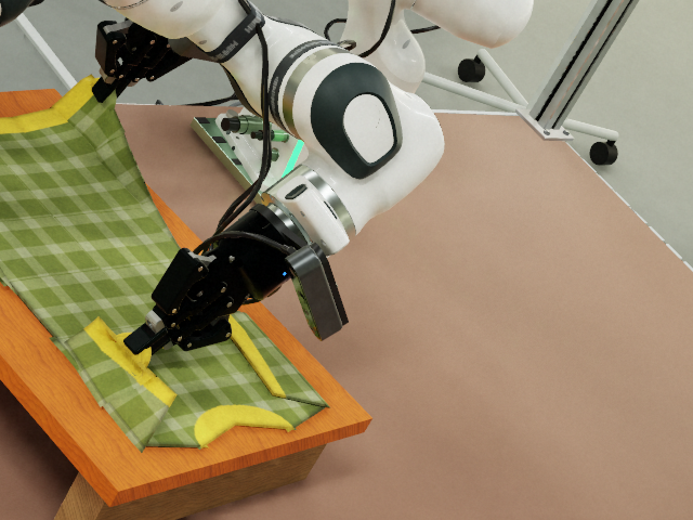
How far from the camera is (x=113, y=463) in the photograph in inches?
68.56

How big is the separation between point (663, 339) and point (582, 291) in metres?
0.127

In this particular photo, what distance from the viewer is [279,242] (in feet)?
6.044

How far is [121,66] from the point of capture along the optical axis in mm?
2110

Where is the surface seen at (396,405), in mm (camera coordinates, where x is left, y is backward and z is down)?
(-57, -2225, 165)

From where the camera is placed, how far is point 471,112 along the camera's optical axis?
2.980 meters

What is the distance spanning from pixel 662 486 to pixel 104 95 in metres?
0.812

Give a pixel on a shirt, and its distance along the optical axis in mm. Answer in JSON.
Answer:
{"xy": [91, 229], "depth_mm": 2021}

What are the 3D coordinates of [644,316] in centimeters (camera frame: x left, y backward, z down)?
(-40.9, -269.4, 7.8)

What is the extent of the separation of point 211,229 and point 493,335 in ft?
1.261

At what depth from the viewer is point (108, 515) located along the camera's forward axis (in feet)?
5.834

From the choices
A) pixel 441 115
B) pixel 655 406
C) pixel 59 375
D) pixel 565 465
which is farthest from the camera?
pixel 441 115

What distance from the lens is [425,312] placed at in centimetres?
242.3

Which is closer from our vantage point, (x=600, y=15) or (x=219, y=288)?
(x=219, y=288)

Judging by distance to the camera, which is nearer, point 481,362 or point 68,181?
point 68,181

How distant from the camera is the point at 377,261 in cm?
247.0

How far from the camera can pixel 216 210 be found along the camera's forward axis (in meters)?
2.386

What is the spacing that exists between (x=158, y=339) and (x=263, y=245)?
131 millimetres
